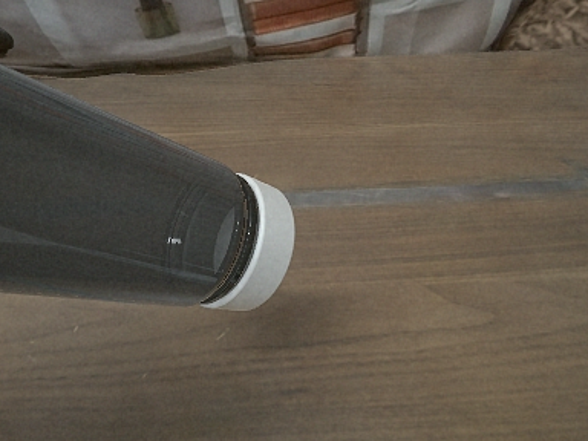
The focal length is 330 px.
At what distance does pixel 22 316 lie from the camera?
0.632 feet

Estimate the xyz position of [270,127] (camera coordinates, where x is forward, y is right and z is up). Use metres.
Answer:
(0.322, -0.023, 0.090)

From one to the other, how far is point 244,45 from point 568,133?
356mm

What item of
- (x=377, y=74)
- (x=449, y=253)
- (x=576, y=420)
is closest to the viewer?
(x=576, y=420)

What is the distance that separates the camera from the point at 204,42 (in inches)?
15.34

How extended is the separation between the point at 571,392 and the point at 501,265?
0.074 meters

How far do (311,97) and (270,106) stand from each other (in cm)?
4.8

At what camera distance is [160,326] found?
0.186 metres

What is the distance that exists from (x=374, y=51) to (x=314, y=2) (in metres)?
0.105

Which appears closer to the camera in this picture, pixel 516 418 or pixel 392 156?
pixel 516 418

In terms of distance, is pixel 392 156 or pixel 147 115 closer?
pixel 392 156

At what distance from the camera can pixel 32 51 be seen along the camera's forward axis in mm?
369

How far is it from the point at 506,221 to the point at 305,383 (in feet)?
0.590

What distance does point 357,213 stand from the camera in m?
0.242

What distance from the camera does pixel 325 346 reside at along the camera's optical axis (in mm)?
177

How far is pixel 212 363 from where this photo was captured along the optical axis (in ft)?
0.564

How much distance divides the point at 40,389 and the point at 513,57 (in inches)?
22.19

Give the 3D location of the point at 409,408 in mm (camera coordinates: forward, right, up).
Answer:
(156, 55, -89)

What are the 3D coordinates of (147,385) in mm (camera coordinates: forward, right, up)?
(166, -73, -82)

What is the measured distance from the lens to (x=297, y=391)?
0.532ft

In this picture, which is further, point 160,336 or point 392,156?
point 392,156

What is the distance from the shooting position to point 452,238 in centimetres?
22.5

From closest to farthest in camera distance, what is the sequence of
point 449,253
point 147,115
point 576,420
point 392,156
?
1. point 576,420
2. point 449,253
3. point 392,156
4. point 147,115
